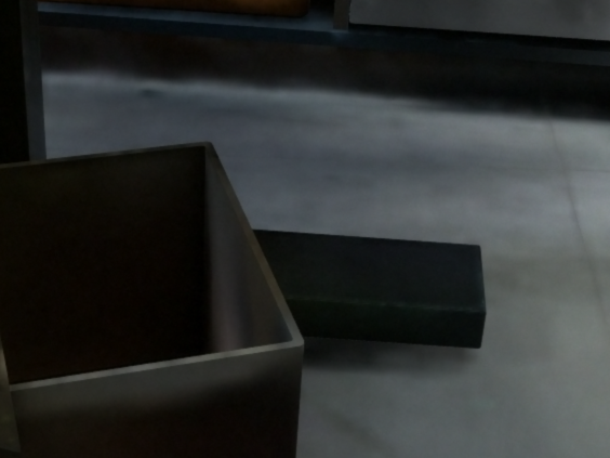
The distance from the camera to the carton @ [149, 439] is 639 mm.
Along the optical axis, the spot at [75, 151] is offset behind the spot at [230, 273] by 278 mm.
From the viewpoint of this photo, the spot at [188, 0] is 1062 mm away.
